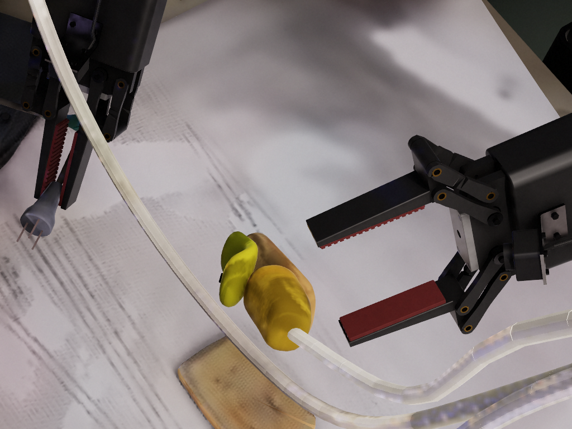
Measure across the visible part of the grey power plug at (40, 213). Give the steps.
Actual span ≈ 2.4 cm
Endpoints: (28, 207), (54, 220)
Span in pixels = √((54 − 28)² + (220 − 207)²) = 29 px
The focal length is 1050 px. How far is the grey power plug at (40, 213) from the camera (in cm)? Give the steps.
Distance from the camera = focal length × actual span / span in pixels = 1050 × 2.4 / 29 = 86.9 cm
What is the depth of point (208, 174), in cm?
113.5
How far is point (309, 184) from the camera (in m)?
1.15
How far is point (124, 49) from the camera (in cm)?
81.3
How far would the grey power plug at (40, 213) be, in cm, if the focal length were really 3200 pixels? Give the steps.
Distance from the camera = focal length × actual span / span in pixels = 3200 × 2.4 / 29 = 264.8 cm
